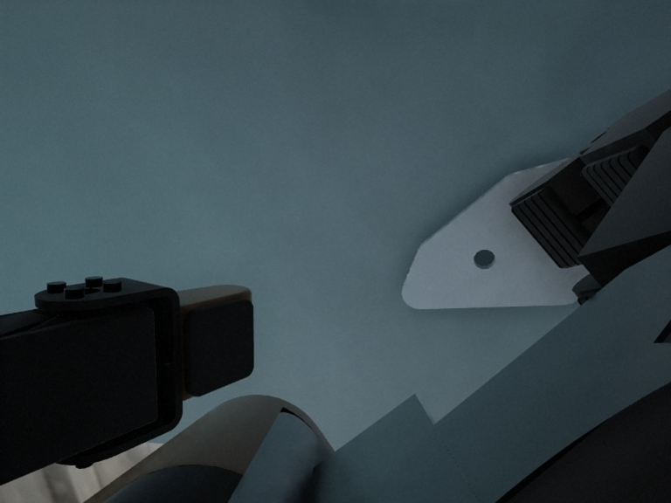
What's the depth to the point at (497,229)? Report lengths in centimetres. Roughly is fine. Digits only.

15

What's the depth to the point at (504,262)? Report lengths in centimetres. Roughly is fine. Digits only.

16

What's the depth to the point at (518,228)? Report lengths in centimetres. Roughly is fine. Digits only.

15

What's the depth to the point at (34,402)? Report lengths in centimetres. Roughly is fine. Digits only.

9

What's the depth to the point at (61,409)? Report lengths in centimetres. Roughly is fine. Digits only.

10

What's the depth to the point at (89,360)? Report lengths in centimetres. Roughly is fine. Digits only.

10

